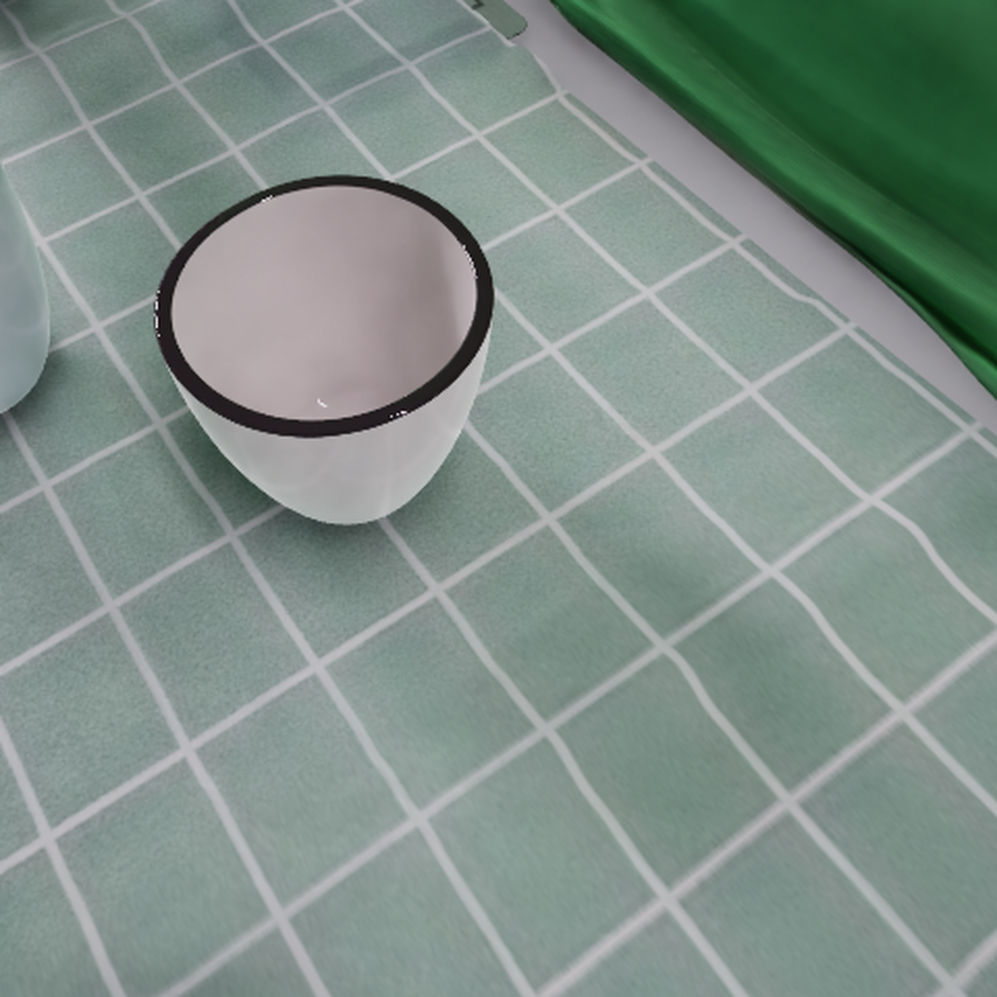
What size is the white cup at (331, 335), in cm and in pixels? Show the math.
Real span ~ 7.8 cm
Edges: (220, 448), (454, 213)
Span in pixels = sqrt((454 - 220)**2 + (448 - 213)**2) = 332 px
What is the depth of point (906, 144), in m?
0.272
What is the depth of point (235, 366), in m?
0.243
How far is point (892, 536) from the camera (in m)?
0.247
